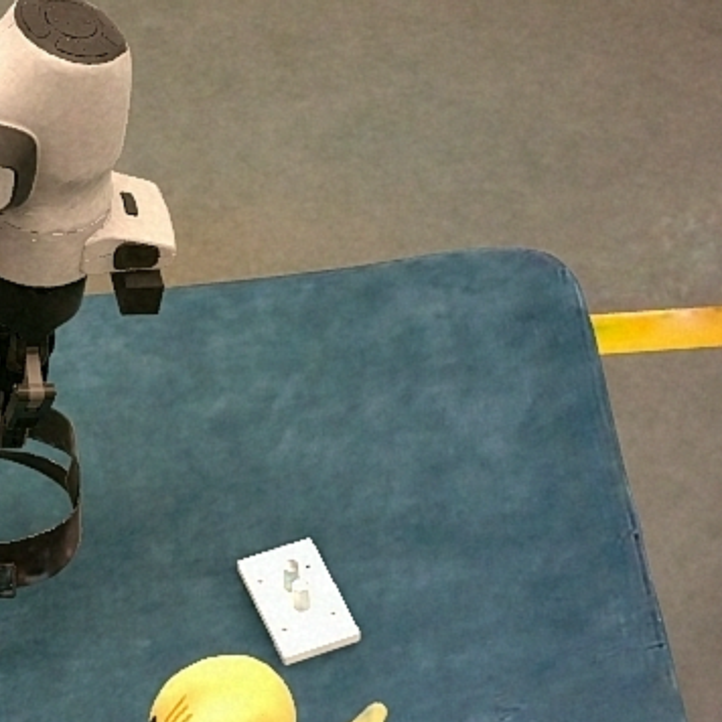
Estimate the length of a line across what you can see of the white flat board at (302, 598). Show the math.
Actual size ~ 6.3 cm
Opposite edges: (261, 619), (334, 583)
Apparent size = sqrt((334 - 261)**2 + (619 - 583)**2) = 81 px
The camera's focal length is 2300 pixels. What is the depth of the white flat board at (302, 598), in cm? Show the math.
Depth = focal length * actual size / apparent size = 2300 * 6.3 / 81 = 178.9 cm
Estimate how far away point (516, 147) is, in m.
3.175
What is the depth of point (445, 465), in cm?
180.8
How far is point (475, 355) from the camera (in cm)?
188.2
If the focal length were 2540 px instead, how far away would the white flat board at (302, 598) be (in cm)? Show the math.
Depth = focal length * actual size / apparent size = 2540 * 6.3 / 81 = 197.6 cm
